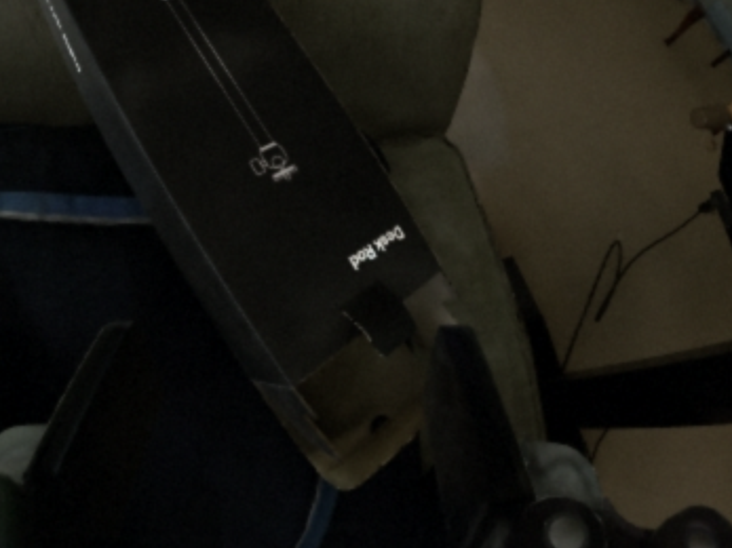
Along the viewing direction, how far away is the long dark box @ <347, 281>? Give it in centimeters. Roughly is fine.
Answer:
17
Along the viewing direction, how far away is the surface at <182, 317>? Give it in centimeters. Roughly is fine.
Answer:
20
Along the viewing direction, how far away is the surface at <638, 165>? Give it in centimeters. Roughly is fine.
Answer:
127
Along the viewing direction, how far away is the surface at <36, 232>? Give it in centimeters. Roughly is fine.
Answer:
18
Along the viewing direction, how far away is the surface at <433, 437>? Give it in centimeters. Roughly is fine.
Answer:
8
Along the viewing direction, how far away is the surface at <648, 439>? Give it in centimeters. Roughly is fine.
Answer:
99
How far is the surface at <95, 300> from me, looking through this camera? Give it in centimeters. Roughly is fine.
Answer:
19
Distance of the surface at <585, 241> from camera < 200 cm?
Answer:
Yes
